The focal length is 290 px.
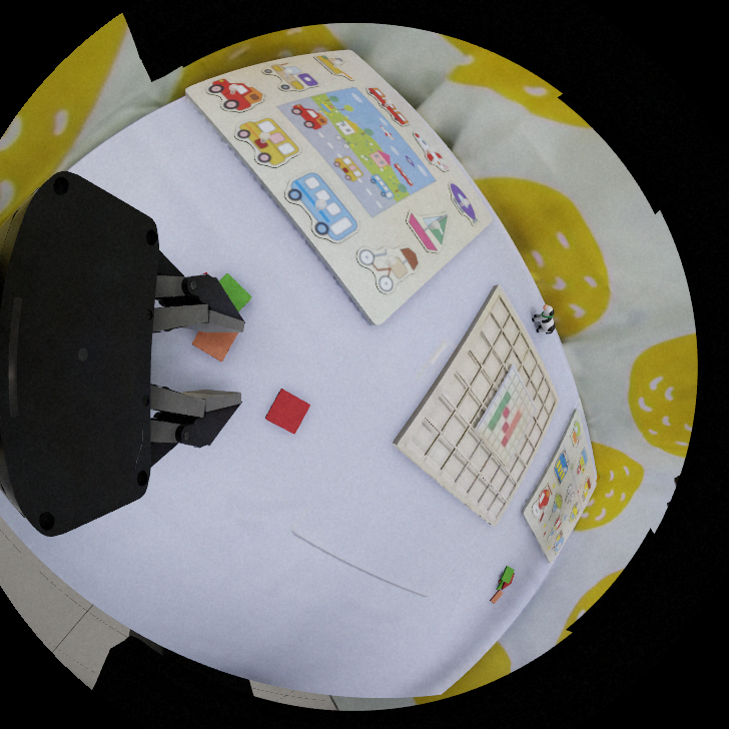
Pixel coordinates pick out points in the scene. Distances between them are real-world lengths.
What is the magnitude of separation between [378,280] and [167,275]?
0.17 meters

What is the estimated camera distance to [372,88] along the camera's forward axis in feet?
0.76

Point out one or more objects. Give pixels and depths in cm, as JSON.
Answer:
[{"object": "wooden grid board", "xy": [472, 380], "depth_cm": 28.9}, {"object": "red square tile", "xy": [291, 407], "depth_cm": 20.8}, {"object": "wooden vehicle puzzle board", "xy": [331, 124], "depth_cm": 21.3}]

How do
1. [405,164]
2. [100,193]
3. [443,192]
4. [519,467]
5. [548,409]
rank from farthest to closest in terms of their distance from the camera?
[548,409], [519,467], [443,192], [405,164], [100,193]

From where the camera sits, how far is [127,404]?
58mm

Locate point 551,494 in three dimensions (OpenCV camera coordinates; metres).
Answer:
(0.315, 0.218, 0.387)

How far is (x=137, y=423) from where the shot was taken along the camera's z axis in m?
0.06

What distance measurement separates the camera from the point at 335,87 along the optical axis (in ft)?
0.70

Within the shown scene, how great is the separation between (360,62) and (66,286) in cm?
41.7

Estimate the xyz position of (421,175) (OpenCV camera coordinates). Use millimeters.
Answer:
(60, -199, 259)

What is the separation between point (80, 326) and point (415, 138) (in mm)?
350

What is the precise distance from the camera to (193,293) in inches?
4.13

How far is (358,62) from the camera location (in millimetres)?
226

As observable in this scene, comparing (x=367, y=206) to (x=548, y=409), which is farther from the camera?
(x=548, y=409)

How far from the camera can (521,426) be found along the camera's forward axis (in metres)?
0.33

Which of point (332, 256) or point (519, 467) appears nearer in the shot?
point (332, 256)

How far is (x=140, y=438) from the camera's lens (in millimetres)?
62

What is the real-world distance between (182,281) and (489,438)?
31.2cm
